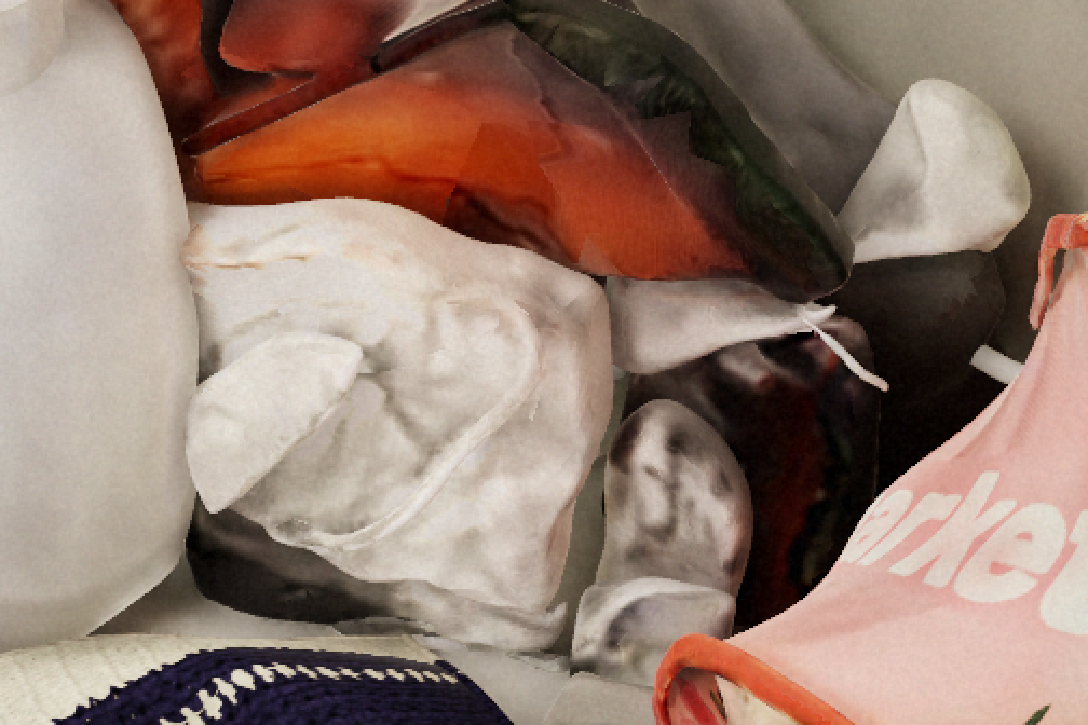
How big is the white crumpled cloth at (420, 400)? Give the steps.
Physical size ≈ 13.9 cm
Opposite edges: (198, 355), (602, 438)
Apparent size = sqrt((602 - 198)^2 + (438 - 355)^2) = 412 px
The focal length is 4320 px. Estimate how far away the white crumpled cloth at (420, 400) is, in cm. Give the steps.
Depth = focal length * physical size / apparent size = 4320 * 13.9 / 412 = 145.7 cm
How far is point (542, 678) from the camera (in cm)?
151.1
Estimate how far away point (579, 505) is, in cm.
156.9
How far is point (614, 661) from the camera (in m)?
1.484
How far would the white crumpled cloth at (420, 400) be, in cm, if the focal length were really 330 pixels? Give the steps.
Depth = focal length * physical size / apparent size = 330 * 13.9 / 412 = 11.1 cm
